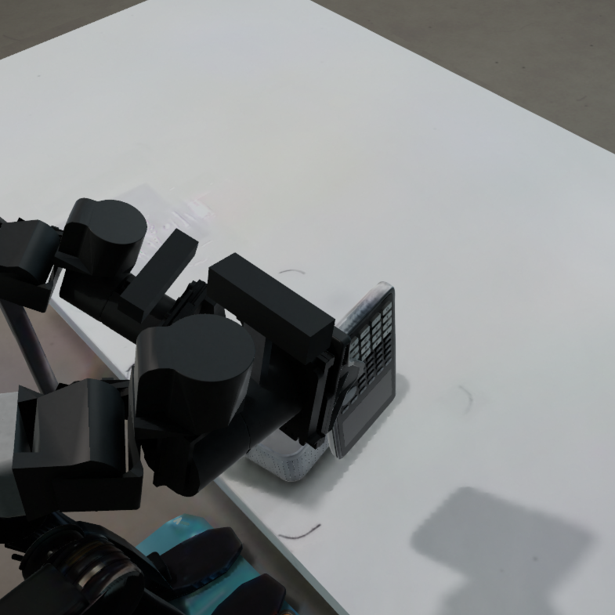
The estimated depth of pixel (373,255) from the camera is 1.241m.
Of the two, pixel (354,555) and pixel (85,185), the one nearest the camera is pixel (354,555).
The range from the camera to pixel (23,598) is 1.156m.
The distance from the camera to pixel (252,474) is 1.011m.
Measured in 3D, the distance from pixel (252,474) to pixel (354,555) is 0.147m.
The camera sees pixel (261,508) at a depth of 0.981m.
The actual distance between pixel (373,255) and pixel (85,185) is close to 0.468m.
